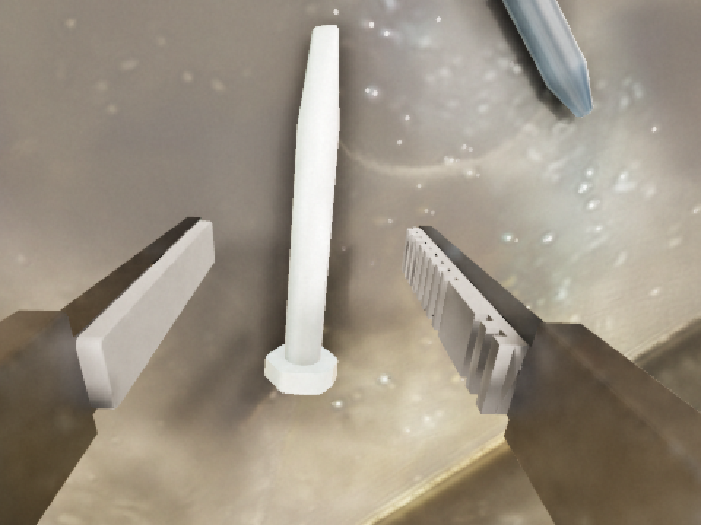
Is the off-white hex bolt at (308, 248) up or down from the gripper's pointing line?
down

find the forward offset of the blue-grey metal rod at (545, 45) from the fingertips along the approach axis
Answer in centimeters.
7.0

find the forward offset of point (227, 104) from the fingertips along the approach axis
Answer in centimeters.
8.1

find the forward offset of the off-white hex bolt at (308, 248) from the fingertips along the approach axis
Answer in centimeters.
5.4

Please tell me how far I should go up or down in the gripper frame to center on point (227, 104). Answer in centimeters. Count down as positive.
-3.6

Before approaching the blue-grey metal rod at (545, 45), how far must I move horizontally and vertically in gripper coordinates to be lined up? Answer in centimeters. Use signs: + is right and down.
[9.3, -5.7]

